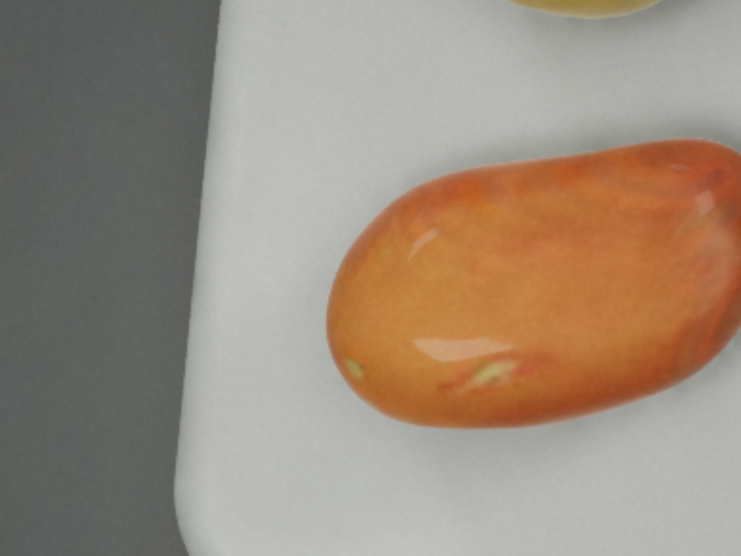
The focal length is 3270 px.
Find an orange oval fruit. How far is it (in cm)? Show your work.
Position in the image: (470, 348)
Edge pixels: (533, 158), (570, 420)
Apparent size = sqrt((570 - 533)**2 + (420 - 158)**2) = 265 px
True size ~ 6.1 cm
Depth = focal length * true size / apparent size = 3270 * 6.1 / 265 = 75.3 cm
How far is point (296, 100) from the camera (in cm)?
80.5
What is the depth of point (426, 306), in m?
0.738
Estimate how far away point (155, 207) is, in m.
0.899
